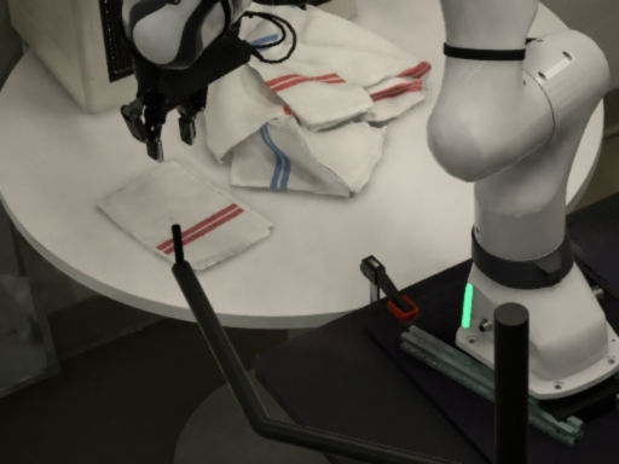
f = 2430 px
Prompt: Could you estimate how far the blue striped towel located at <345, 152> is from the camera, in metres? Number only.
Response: 3.48

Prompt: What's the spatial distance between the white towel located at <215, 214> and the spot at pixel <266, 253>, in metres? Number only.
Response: 0.11

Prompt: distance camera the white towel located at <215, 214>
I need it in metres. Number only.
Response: 3.43

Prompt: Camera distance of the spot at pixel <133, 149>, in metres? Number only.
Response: 3.56

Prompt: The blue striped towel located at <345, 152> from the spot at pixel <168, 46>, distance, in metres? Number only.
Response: 0.57

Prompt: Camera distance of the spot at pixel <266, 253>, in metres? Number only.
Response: 3.37

